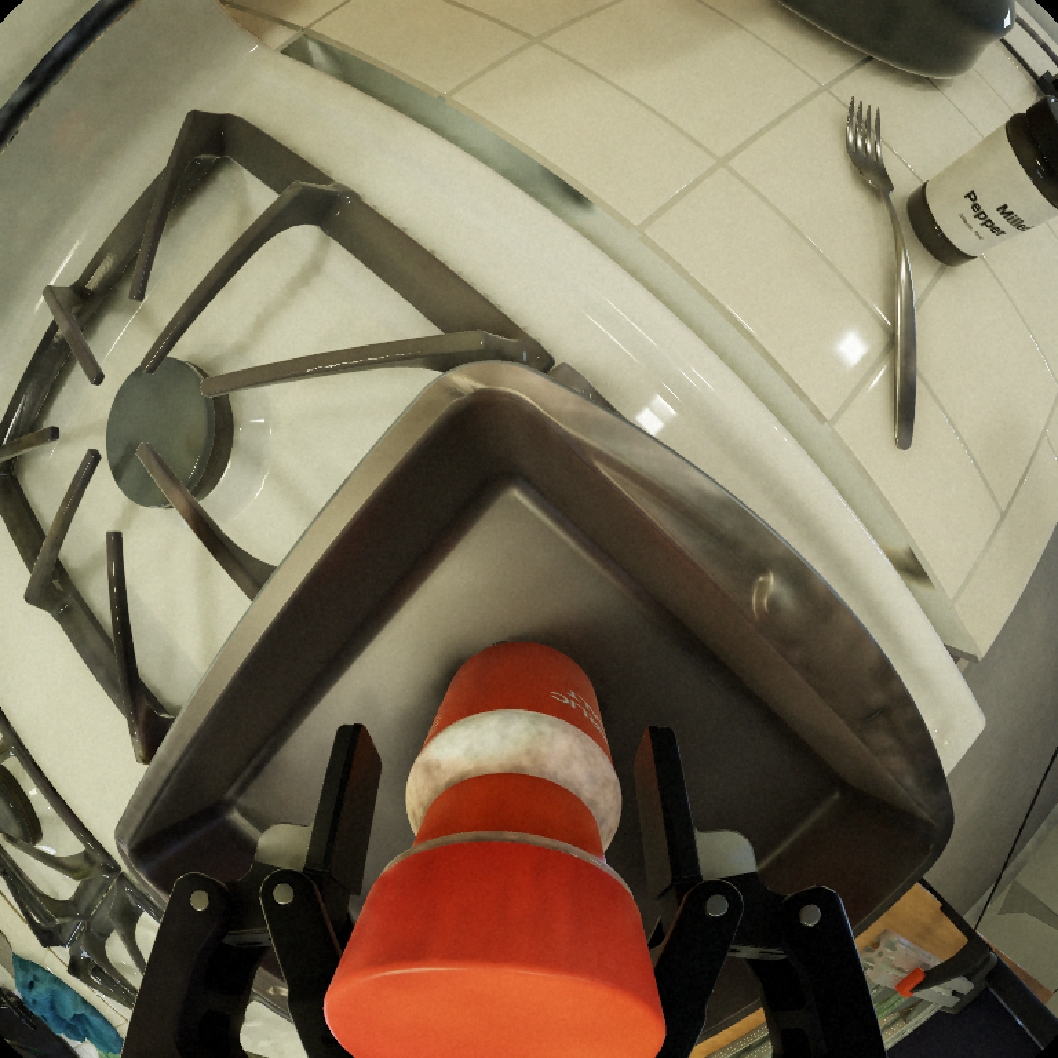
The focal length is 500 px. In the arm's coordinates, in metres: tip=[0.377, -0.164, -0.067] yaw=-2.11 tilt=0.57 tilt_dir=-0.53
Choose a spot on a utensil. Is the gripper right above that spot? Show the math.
Utensil: at (879, 177)
Where the gripper would land: (510, 681)
Error right in the picture ≈ 0.175 m
Error up in the picture ≈ 0.216 m
Picture right, in the arm's axes = (cos(yaw), sin(yaw)) = (cos(-2.11), sin(-2.11)) = (-0.513, -0.858)
Picture up, in the arm's axes = (-sin(yaw), cos(yaw)) = (0.858, -0.513)
Move = error right × picture right + error up × picture up = 0.175 × (-0.513, -0.858) + 0.216 × (0.858, -0.513) = (0.096, -0.261) m
Target = tip + move = (0.377, -0.164) + (0.096, -0.261) = (0.473, -0.425) m
Length of the move = √(0.096² + (-0.261)²) = 0.278 m
Lined up (within 0.02 m)? 0.278 ≥ 0.02, so no
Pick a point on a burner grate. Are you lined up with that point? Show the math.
Burner grate: at (400, 267)
Where the gripper would land: (510, 681)
Error right in the picture ≈ -0.043 m
Error up in the picture ≈ 0.143 m
Picture right, in the arm's axes = (cos(yaw), sin(yaw)) = (cos(-2.11), sin(-2.11)) = (-0.513, -0.858)
Picture up, in the arm's axes = (-sin(yaw), cos(yaw)) = (0.858, -0.513)
Move = error right × picture right + error up × picture up = -0.043 × (-0.513, -0.858) + 0.143 × (0.858, -0.513) = (0.145, -0.036) m
Target = tip + move = (0.377, -0.164) + (0.145, -0.036) = (0.522, -0.200) m
Length of the move = √(0.145² + (-0.036)²) = 0.149 m
Lined up (within 0.02 m)? 0.149 ≥ 0.02, so no
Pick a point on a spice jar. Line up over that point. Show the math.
Spice jar: at (963, 221)
Where the gripper would land: (510, 681)
Error right in the picture ≈ 0.197 m
Error up in the picture ≈ 0.183 m
Picture right, in the arm's axes = (cos(yaw), sin(yaw)) = (cos(-2.11), sin(-2.11)) = (-0.513, -0.858)
Picture up, in the arm's axes = (-sin(yaw), cos(yaw)) = (0.858, -0.513)
Move = error right × picture right + error up × picture up = 0.197 × (-0.513, -0.858) + 0.183 × (0.858, -0.513) = (0.056, -0.263) m
Target = tip + move = (0.377, -0.164) + (0.056, -0.263) = (0.433, -0.427) m
Length of the move = √(0.056² + (-0.263)²) = 0.269 m
Lined up before the move (within 0.02 m)? 0.269 ≥ 0.02, so no
